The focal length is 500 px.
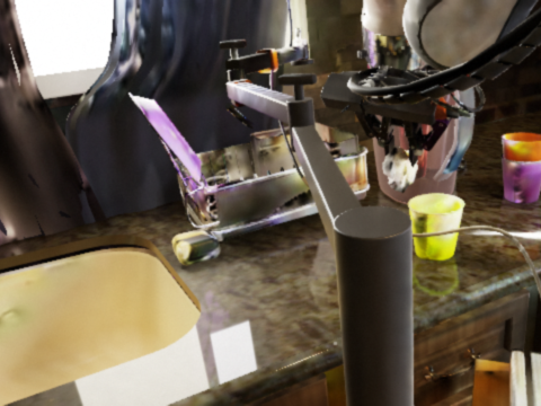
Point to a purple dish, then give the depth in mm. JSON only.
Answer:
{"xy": [156, 115], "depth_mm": 747}

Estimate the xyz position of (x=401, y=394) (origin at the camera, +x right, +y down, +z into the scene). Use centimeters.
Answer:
(5.8, 8.4, 21.6)

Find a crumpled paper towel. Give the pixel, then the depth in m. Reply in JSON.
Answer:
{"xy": [400, 173], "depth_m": 0.698}

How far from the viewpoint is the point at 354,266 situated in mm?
193

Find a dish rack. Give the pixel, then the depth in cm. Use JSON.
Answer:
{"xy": [241, 205], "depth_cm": 84.7}

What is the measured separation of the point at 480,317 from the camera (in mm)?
708

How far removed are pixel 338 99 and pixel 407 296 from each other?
1.306 ft

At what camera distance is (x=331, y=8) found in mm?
1121

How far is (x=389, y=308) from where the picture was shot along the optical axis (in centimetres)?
19.7

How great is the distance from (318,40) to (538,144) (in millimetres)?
537

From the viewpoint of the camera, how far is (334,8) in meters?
1.123

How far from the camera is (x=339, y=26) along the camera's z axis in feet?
3.747

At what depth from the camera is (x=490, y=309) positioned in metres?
0.713

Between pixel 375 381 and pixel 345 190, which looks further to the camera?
pixel 345 190

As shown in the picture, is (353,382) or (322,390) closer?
(353,382)

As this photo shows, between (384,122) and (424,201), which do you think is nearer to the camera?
(384,122)

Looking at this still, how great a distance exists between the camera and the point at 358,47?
3.862 ft

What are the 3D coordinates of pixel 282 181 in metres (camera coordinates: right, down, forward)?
(0.021, -0.038, 0.861)

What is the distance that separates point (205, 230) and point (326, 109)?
504mm

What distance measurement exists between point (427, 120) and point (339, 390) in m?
0.381
